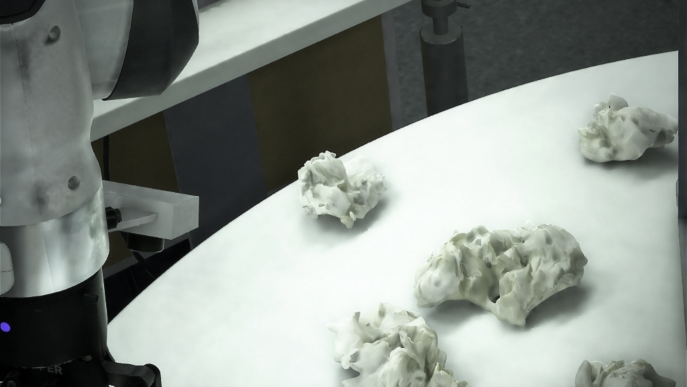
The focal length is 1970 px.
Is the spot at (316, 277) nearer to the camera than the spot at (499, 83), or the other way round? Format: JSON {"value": "spot at (316, 277)"}
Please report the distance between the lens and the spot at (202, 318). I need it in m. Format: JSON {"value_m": 1.38}
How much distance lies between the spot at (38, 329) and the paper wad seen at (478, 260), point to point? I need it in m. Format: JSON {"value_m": 0.38}
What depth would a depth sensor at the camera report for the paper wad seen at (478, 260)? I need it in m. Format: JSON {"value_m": 1.37}
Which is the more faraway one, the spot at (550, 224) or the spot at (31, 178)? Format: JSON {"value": "spot at (550, 224)"}
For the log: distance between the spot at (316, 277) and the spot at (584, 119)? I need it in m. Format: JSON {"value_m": 0.26}
